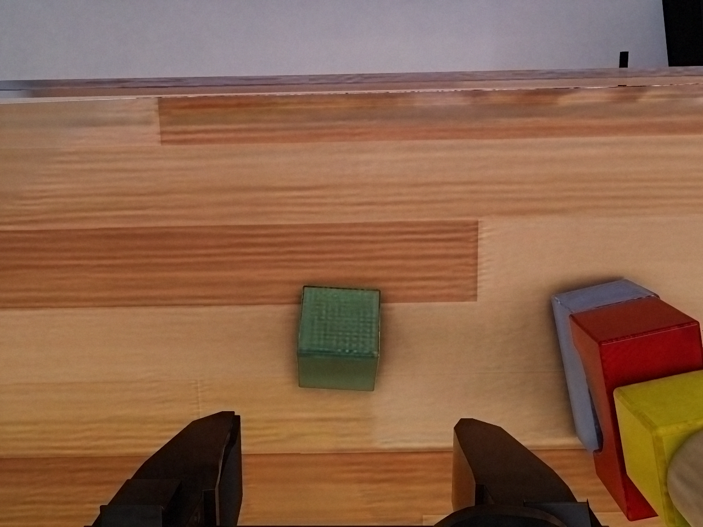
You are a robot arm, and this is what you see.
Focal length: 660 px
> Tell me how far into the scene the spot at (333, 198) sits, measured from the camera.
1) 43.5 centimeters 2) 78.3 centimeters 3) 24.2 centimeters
3
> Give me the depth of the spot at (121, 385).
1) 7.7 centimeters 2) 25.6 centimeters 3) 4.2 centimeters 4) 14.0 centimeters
2
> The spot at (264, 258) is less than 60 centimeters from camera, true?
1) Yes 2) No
1
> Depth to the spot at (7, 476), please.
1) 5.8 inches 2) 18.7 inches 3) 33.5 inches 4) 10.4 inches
4
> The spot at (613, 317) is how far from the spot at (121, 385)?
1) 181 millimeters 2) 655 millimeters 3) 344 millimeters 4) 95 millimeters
1
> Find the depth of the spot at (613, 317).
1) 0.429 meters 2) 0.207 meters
2
